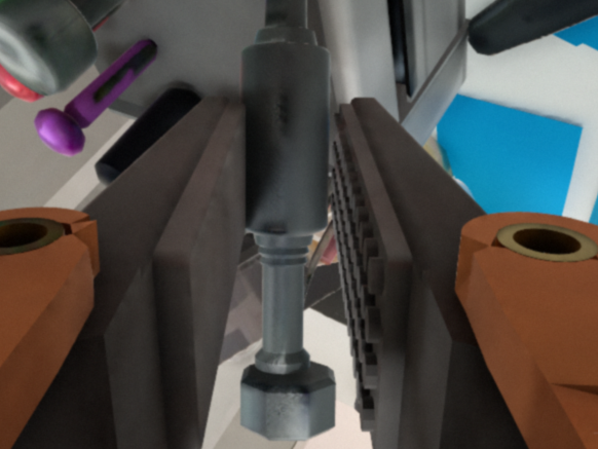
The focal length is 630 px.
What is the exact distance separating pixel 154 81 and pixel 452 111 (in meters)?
0.134

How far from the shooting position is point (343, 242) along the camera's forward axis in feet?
0.269

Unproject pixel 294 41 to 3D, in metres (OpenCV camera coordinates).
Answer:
(-0.001, -0.030, 0.103)

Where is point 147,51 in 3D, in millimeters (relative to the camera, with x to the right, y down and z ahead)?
(-50, -57, 208)

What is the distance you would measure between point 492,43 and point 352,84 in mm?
89

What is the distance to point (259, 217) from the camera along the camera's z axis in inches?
4.12

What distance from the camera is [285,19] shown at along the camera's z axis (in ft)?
0.342

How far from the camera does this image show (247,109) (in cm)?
10.5

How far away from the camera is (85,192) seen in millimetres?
320

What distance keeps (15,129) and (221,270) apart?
1.025 ft

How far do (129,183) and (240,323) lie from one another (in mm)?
359

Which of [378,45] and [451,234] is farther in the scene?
[378,45]

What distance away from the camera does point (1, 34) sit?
0.104 meters

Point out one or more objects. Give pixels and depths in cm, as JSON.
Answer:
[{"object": "grey screwdriver", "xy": [285, 134], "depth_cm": 10.2}]

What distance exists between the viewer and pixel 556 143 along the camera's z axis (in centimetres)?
26.5

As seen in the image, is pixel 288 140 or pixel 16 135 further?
pixel 16 135

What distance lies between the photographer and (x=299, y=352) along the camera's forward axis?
11.2 cm

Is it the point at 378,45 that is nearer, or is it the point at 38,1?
the point at 38,1
